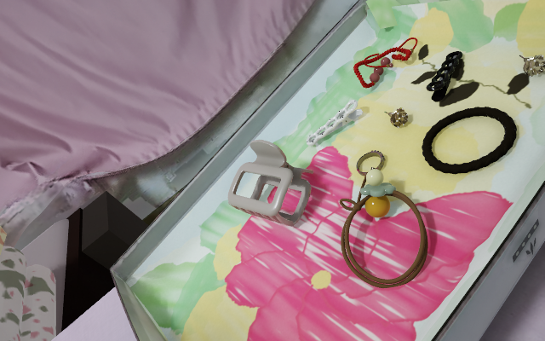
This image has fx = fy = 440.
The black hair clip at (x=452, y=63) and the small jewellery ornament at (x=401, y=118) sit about 6.7 centimeters from each other.
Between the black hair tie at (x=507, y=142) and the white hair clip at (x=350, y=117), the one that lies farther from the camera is the white hair clip.
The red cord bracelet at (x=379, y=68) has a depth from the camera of 39.2 centimeters.
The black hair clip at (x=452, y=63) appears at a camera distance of 35.1 centimeters.
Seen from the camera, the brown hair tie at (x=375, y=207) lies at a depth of 28.3 centimeters.
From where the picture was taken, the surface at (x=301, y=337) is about 26.6 centimeters away.
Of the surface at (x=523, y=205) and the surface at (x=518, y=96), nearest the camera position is the surface at (x=523, y=205).
